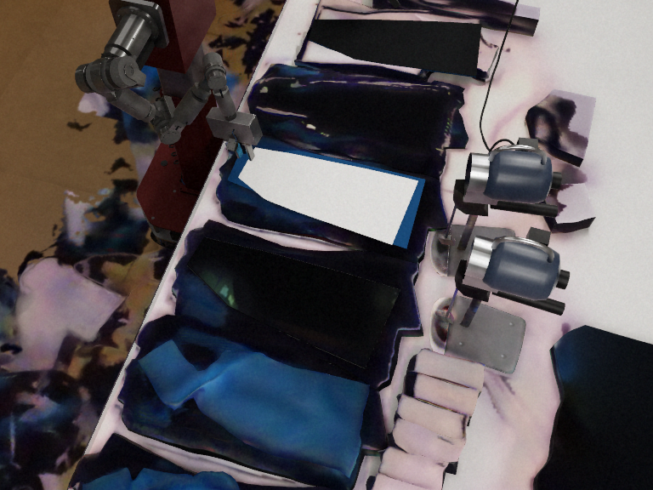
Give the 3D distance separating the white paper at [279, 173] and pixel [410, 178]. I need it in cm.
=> 40
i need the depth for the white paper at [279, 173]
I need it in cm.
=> 212
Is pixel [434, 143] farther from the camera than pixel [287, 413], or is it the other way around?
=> pixel [434, 143]
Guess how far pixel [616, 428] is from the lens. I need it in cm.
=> 174
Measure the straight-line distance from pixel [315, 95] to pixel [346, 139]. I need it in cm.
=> 21
